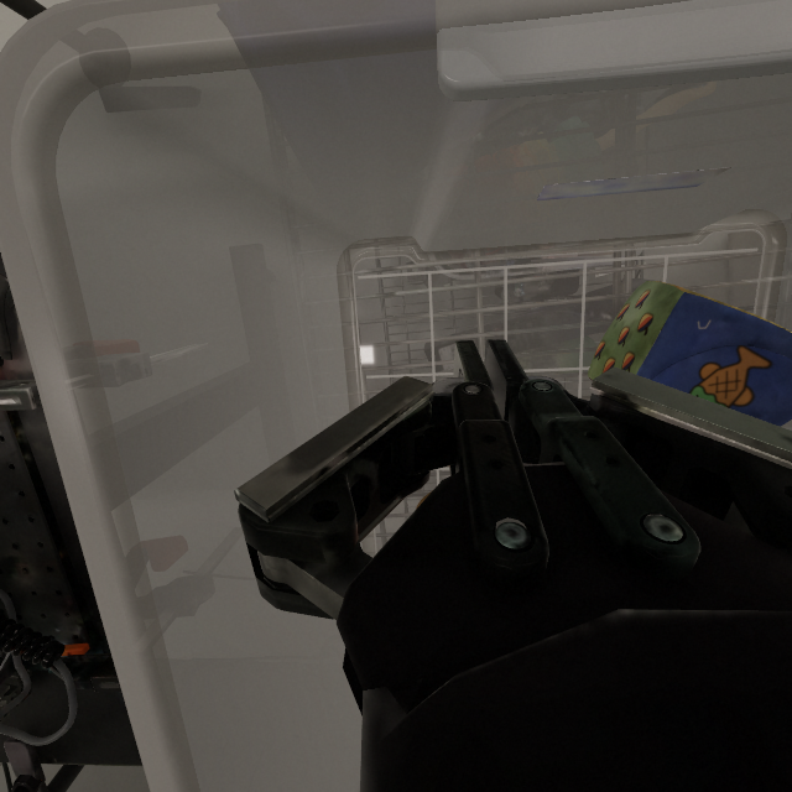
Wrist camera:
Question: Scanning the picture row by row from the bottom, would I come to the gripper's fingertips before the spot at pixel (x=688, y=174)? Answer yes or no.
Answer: yes

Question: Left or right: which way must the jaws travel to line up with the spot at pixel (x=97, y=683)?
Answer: left

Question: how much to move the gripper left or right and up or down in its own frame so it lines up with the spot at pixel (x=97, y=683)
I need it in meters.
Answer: left by 0.293; down by 0.336

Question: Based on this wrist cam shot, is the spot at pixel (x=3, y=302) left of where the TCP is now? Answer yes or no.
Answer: yes

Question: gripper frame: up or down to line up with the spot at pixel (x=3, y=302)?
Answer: down

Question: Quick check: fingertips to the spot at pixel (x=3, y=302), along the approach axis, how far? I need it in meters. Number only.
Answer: 0.177

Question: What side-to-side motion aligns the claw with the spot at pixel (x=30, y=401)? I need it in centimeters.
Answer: left by 29.2

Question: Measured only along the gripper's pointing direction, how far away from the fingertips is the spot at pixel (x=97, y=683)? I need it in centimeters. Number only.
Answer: 5.5

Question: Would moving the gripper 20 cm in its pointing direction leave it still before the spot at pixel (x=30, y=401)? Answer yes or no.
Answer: no

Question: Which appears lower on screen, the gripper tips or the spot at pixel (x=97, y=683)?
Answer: the spot at pixel (x=97, y=683)

